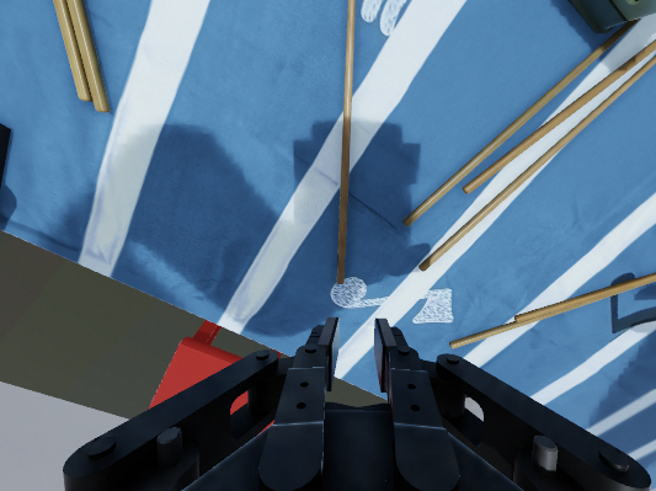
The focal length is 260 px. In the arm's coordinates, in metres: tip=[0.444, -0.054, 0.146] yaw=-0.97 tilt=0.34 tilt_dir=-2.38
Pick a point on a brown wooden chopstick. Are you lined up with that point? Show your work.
Brown wooden chopstick: pixel (346, 153)
Going straight down, the gripper lands at: (350, 250)
Offset right in the picture ≈ -0.005 m
Offset up in the picture ≈ 0.088 m
Picture right, in the arm's axes = (cos(yaw), sin(yaw)) = (cos(-0.97), sin(-0.97)) = (0.565, -0.825)
Picture up, in the arm's axes = (-sin(yaw), cos(yaw)) = (0.825, 0.565)
Move = offset right × picture right + offset up × picture up = -0.005 × (0.565, -0.825) + 0.088 × (0.825, 0.565) = (0.070, 0.054) m
Goal = tip + move = (0.444, -0.054) + (0.070, 0.054) = (0.514, 0.000) m
Length of the move = √(0.070² + 0.054²) = 0.088 m
Lined up (within 0.02 m)? 0.088 ≥ 0.02, so no
